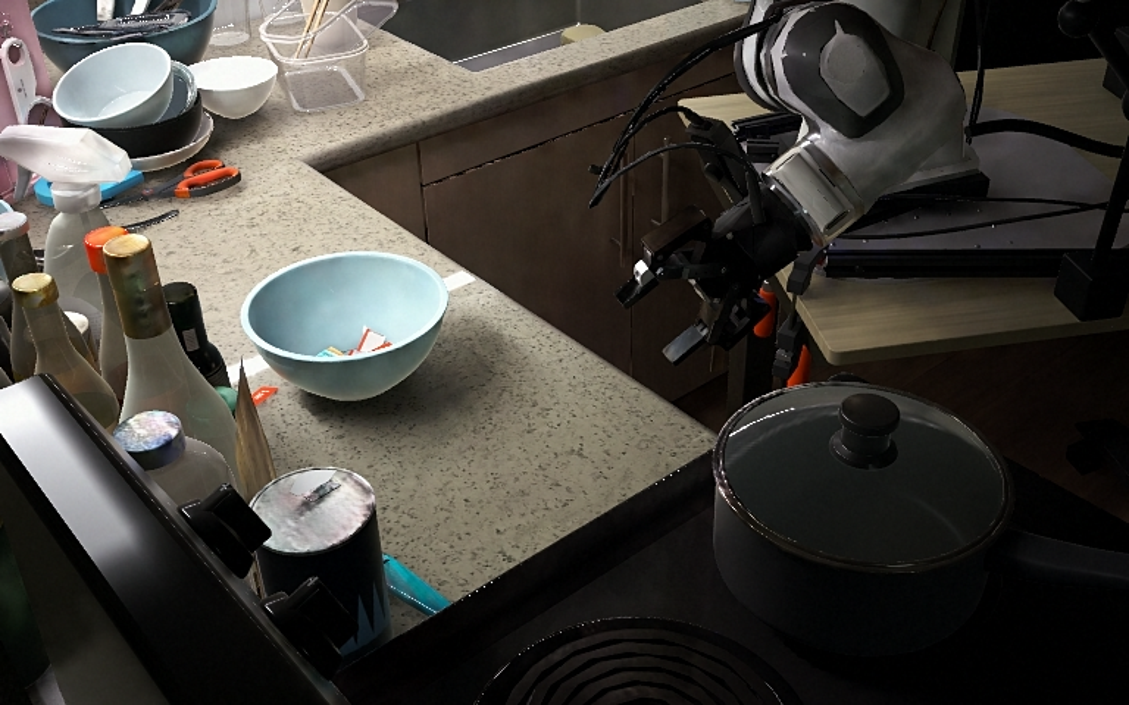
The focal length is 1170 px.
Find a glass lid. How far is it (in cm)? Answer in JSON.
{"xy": [940, 472], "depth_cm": 73.6}
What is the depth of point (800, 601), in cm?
72.0
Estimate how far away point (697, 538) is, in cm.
85.2
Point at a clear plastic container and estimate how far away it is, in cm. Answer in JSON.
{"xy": [330, 72], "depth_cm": 158.1}
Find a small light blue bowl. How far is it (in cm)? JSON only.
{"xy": [103, 75], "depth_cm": 148.6}
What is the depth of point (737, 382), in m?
1.806
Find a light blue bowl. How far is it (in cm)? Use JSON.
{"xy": [397, 303], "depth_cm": 113.2}
